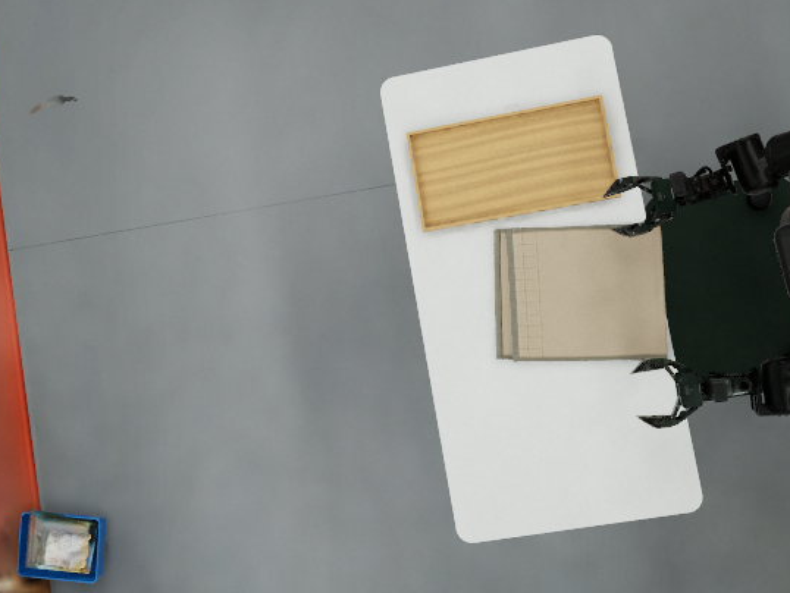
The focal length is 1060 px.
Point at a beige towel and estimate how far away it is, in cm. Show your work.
Location: (602, 317)
Edge pixels: (495, 295), (665, 291)
Size in pixels = sqrt((665 - 495)^2 + (295 - 291)^2) = 170 px
Actual size ≈ 41.2 cm
Depth = focal length * actual size / size in pixels = 1060 * 41.2 / 170 = 256.9 cm
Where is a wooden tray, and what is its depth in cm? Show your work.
Location: (505, 172)
Edge pixels: (418, 181), (607, 146)
Size in pixels = sqrt((607 - 418)^2 + (181 - 146)^2) = 192 px
Actual size ≈ 48.2 cm
Depth = focal length * actual size / size in pixels = 1060 * 48.2 / 192 = 266.1 cm
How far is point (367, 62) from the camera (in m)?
3.605
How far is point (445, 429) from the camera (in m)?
2.664
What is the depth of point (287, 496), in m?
3.527
